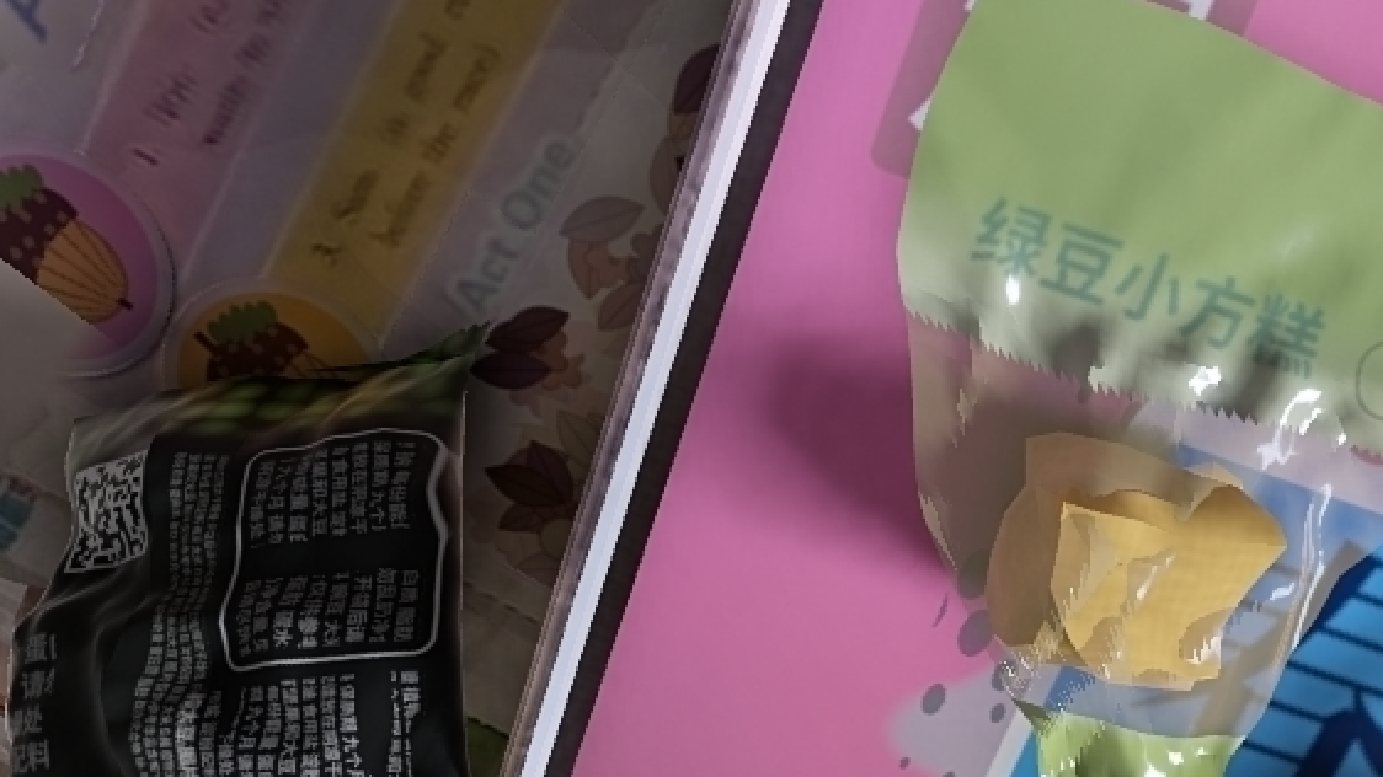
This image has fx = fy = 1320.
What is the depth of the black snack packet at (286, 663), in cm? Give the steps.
Physical size ~ 5.1 cm
Edge pixels: (12, 669), (462, 660)
Apparent size = sqrt((462 - 12)**2 + (669 - 660)**2) = 450 px
Depth = focal length * physical size / apparent size = 1320 * 5.1 / 450 = 15.0 cm
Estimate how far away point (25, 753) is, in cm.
14.4
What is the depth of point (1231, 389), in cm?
15.1
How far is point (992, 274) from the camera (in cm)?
14.6
